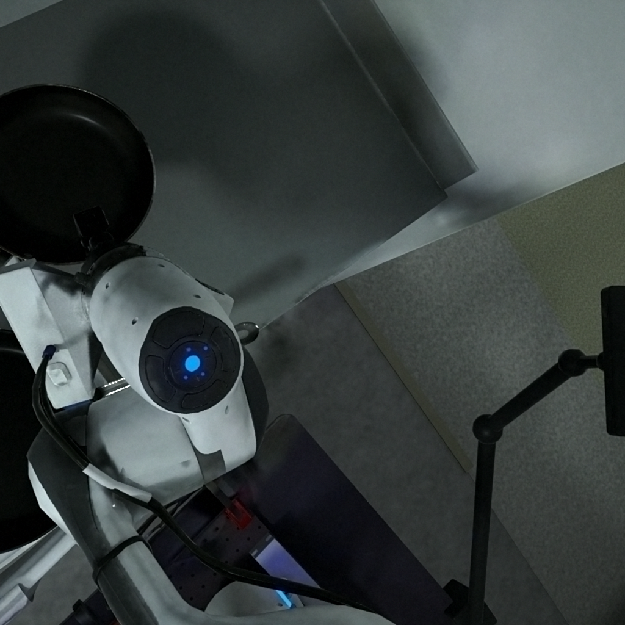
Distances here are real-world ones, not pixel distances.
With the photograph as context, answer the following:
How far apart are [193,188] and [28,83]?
0.261m

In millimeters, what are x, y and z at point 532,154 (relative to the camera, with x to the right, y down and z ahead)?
(302, -217, 873)

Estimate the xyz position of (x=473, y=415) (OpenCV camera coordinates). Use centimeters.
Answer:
(53.1, 34.0, 209.1)

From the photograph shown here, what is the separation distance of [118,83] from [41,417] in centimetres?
62.4

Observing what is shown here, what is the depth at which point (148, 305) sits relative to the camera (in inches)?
16.57

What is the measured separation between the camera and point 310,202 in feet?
3.264

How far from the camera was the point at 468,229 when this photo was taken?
215.8cm

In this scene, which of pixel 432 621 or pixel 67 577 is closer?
pixel 432 621

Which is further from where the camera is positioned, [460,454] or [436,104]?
[460,454]

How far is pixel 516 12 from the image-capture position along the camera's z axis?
0.763 meters

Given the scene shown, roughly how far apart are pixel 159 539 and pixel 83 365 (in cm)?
57.6

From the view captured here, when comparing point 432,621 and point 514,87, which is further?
point 432,621

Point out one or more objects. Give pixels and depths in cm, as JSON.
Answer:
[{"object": "white bar", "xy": [39, 561], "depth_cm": 87.6}]

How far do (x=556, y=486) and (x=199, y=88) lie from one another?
1.826 metres

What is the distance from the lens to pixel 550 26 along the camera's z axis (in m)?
0.737

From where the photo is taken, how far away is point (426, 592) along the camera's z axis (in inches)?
45.80

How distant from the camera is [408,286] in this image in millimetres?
2062

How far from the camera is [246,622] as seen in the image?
1.284 feet
